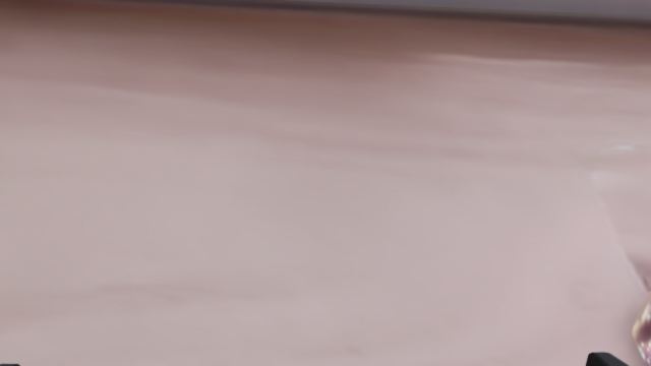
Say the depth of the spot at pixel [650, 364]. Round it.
29 cm

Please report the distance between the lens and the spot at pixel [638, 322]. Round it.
29 cm

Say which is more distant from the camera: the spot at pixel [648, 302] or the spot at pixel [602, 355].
the spot at pixel [648, 302]

